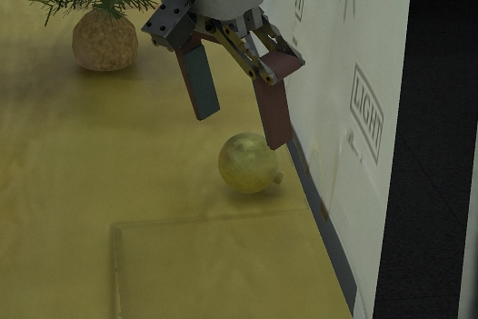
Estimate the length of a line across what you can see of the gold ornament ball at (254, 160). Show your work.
Real span ≈ 4.8 cm
Edges: (219, 171), (278, 154)
Span in the image = √((278 - 219)² + (171 - 154)²) = 61 px
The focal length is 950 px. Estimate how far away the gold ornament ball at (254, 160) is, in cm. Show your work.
Depth = focal length × real span / span in the image = 950 × 4.8 / 61 = 74.8 cm
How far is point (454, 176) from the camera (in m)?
2.516
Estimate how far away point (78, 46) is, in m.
1.018
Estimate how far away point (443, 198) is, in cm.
239.9
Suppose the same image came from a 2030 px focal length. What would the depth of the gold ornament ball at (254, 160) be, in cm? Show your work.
Depth = focal length × real span / span in the image = 2030 × 4.8 / 61 = 159.7 cm
